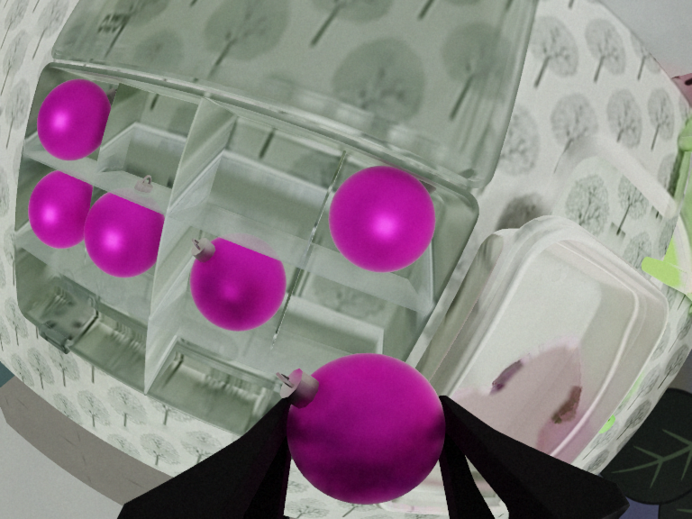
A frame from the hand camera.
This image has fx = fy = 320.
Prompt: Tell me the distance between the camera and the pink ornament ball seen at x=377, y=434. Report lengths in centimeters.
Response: About 7.7 cm from the camera.

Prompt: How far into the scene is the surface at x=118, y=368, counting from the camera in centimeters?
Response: Estimated at 18.1 cm.

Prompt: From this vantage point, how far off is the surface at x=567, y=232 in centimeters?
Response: 12.2 cm or so.

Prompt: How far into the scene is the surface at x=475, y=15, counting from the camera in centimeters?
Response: Looks like 14.4 cm.

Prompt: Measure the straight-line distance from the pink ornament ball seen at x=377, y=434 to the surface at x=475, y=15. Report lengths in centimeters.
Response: Approximately 22.0 cm.

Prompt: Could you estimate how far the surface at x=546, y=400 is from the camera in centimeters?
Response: I'd say 22.3 cm.

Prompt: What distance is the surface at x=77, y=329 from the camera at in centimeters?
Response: Around 18.8 cm.

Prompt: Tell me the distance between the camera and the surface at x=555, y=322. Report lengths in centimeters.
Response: About 21.4 cm.

